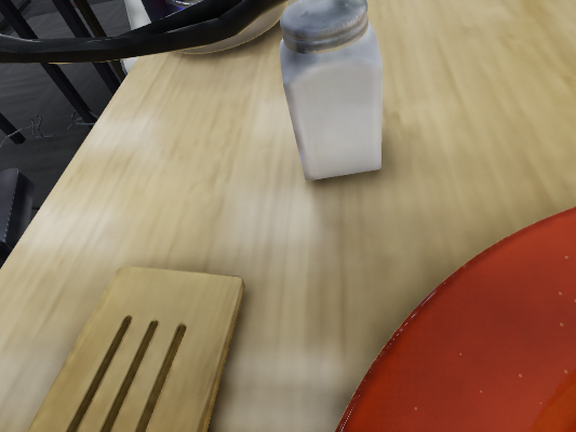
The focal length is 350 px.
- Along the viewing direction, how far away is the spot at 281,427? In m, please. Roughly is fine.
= 0.10
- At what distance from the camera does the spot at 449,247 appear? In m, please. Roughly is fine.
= 0.13
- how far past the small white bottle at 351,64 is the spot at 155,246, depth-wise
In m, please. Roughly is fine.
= 0.04
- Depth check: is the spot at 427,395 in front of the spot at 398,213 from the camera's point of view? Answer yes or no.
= Yes.
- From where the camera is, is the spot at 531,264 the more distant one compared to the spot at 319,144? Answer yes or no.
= No.
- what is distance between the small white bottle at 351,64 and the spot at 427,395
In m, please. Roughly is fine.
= 0.10
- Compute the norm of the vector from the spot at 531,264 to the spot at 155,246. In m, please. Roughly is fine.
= 0.14
